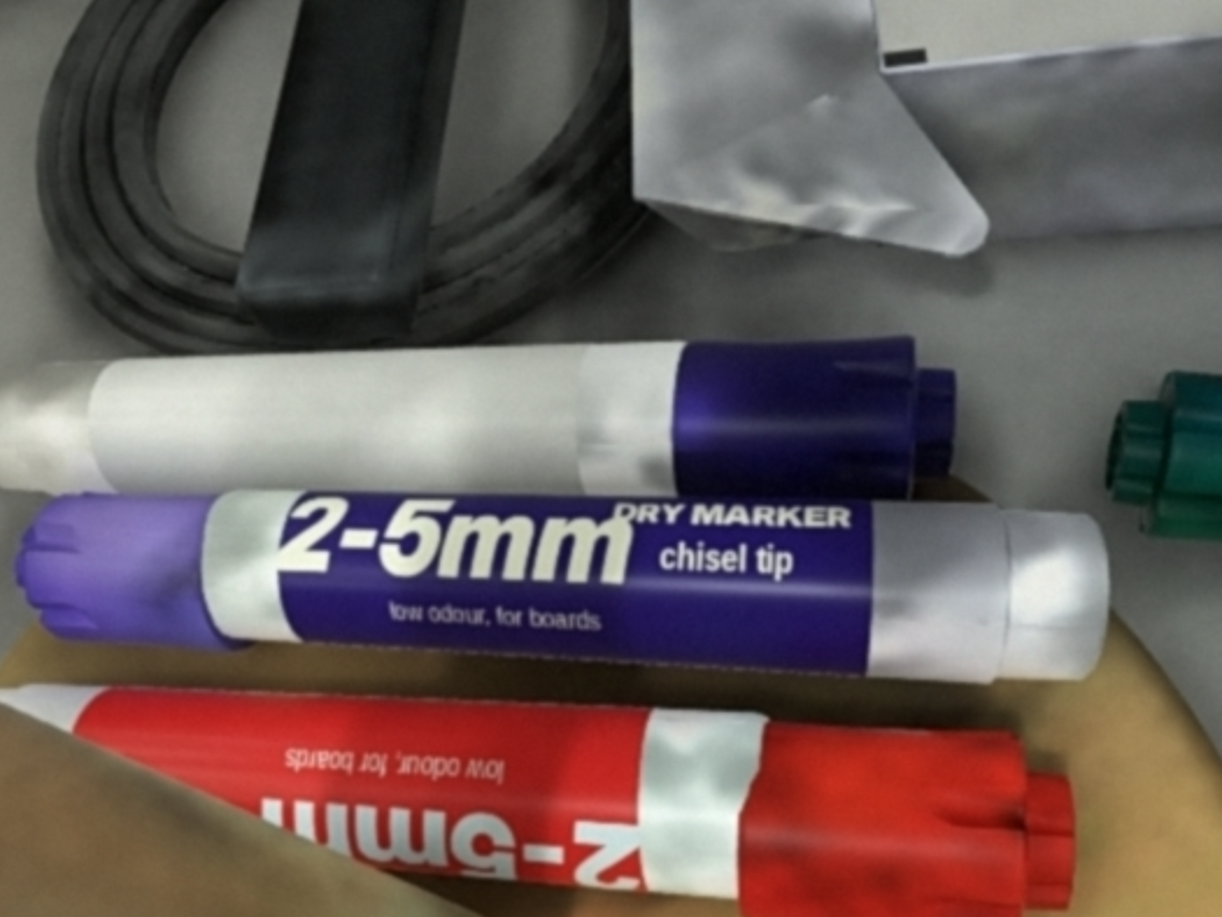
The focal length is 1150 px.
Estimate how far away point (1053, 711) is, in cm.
11.9
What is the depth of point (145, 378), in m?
0.146
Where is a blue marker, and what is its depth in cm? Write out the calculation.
Pixel: (648, 550)
Edges: (202, 573), (1107, 596)
Size in pixels = sqrt((1107 - 202)**2 + (596 - 573)**2) = 905 px
Physical size ~ 9.5 cm
Distance from the camera = focal length * physical size / size in pixels = 1150 * 9.5 / 905 = 12.1 cm
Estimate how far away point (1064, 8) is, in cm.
13.3
